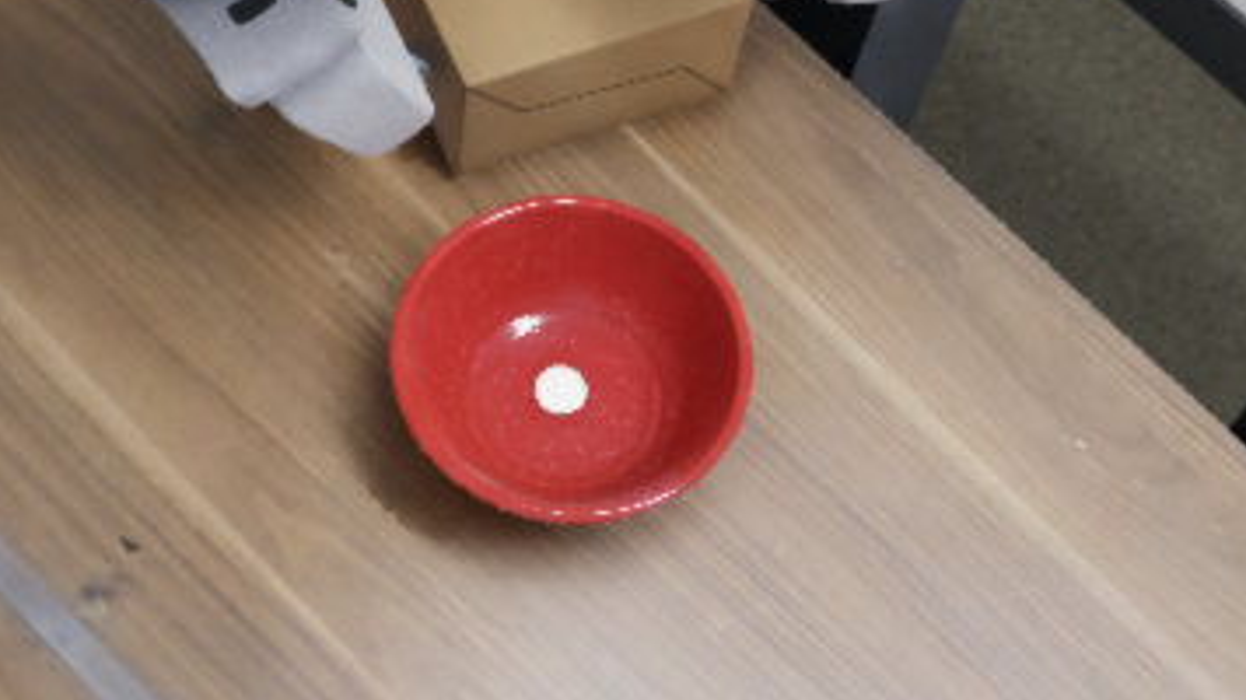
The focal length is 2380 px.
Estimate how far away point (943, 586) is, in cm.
111.5
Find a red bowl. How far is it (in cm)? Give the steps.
Location: (467, 334)
Edge pixels: (388, 360), (751, 360)
Span in the image = 751 - 388 = 363 px
Actual span ~ 16.3 cm
Depth = focal length * actual span / span in the image = 2380 * 16.3 / 363 = 106.9 cm
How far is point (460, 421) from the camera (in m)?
1.098
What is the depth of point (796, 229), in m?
1.197
